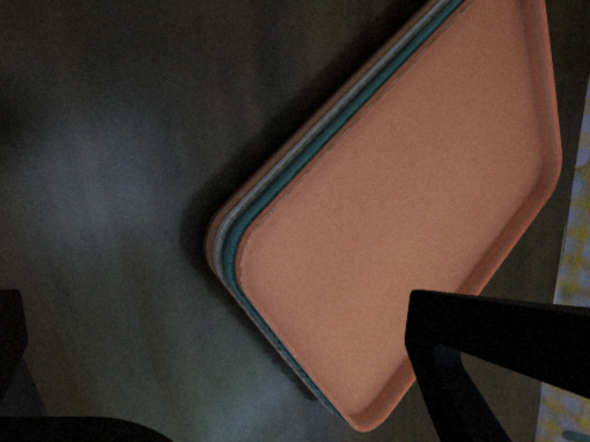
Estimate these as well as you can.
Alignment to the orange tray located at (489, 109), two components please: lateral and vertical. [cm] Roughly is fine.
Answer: 20 right / 4 up
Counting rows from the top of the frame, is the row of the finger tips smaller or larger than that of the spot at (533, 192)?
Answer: larger
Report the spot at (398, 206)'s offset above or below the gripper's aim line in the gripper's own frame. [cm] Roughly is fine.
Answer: 3 down
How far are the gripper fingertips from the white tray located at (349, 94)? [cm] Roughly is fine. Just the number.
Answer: 20
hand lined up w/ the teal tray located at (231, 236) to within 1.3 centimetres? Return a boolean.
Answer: false
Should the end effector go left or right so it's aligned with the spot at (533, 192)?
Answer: right
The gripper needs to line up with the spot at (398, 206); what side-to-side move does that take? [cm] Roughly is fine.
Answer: 12 right
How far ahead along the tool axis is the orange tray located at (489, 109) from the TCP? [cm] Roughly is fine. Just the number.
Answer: 26
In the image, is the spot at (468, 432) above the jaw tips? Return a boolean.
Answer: false
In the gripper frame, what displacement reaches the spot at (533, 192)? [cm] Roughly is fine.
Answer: 28 right / 4 down / 31 forward
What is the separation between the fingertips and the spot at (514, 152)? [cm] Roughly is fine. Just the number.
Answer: 37
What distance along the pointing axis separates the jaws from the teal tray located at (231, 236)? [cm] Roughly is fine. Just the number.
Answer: 13
